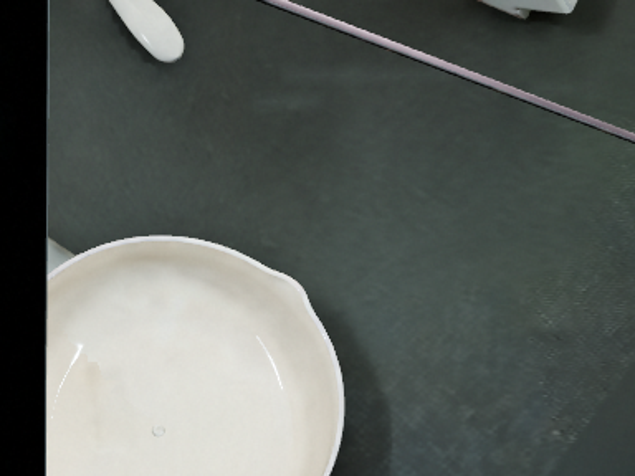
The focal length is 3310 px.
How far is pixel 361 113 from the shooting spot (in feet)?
3.753

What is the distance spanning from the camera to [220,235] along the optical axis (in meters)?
1.123

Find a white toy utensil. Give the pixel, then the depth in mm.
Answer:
[138, 17], 1141 mm

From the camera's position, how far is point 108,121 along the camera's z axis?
113.5cm

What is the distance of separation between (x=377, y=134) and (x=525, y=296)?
0.076m

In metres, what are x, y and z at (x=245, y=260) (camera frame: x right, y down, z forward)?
(-0.024, 0.007, 1.087)

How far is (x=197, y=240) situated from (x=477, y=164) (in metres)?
0.111

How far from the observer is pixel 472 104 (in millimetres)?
1148

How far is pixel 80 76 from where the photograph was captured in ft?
3.739

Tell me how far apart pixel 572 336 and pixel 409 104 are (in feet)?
0.327

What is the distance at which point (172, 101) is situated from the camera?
113.9 centimetres

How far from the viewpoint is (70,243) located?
111.7 cm

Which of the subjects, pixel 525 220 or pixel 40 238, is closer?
pixel 40 238

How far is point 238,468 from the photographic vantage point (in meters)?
1.091

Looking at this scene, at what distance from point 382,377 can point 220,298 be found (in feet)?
0.199

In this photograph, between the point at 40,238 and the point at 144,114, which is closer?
the point at 40,238

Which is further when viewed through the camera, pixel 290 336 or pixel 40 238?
pixel 290 336

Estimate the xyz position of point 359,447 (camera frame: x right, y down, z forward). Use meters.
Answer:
(0.014, 0.070, 1.100)
